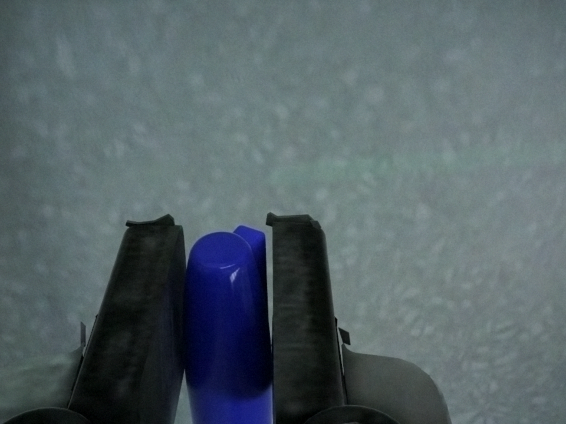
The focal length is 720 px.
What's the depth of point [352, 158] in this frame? Approximately 202 millimeters
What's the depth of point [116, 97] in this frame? Approximately 189 millimeters
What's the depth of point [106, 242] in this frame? Approximately 208 millimeters
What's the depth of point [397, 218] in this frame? Approximately 212 millimeters
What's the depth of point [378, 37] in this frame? Approximately 187 millimeters
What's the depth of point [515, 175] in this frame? Approximately 209 millimeters
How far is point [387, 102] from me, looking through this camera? Approximately 195 millimeters
